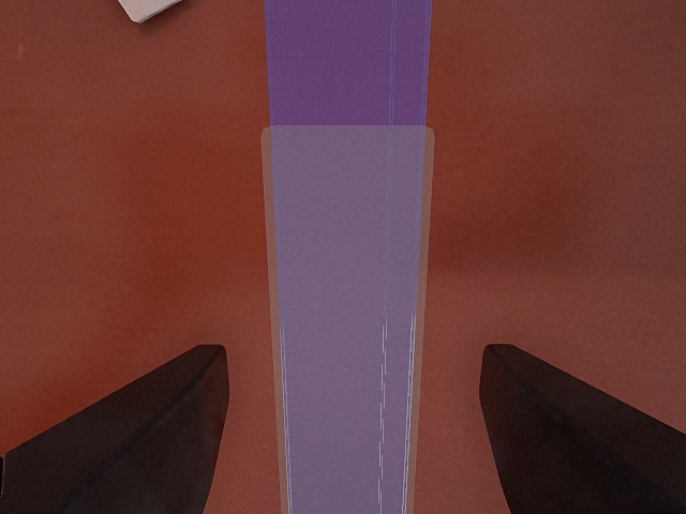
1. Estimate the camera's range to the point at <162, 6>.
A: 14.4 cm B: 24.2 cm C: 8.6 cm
C
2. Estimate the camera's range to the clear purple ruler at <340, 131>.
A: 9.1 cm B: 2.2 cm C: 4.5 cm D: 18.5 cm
A
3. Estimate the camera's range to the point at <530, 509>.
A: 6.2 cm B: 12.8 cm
A
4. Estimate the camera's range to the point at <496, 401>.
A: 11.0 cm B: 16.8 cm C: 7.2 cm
C
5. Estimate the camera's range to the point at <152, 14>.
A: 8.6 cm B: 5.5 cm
A
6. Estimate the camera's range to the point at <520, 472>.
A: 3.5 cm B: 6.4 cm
B
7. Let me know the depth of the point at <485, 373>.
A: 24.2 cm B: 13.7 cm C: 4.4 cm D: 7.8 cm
D
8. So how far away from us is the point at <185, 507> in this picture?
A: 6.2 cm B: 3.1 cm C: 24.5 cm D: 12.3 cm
A
